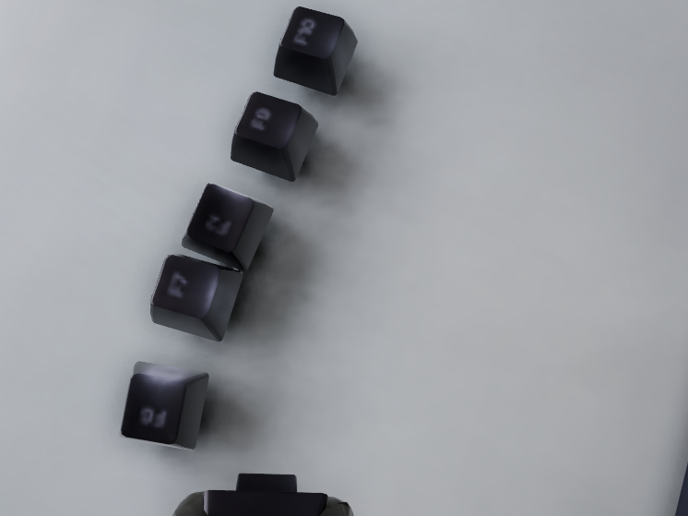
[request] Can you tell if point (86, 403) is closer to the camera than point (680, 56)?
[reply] yes
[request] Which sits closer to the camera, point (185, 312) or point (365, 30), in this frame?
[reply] point (185, 312)
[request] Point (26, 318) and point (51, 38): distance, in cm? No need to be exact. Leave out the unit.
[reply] 8
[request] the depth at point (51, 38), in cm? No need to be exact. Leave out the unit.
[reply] 17
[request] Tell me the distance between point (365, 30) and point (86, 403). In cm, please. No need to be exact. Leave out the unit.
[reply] 12
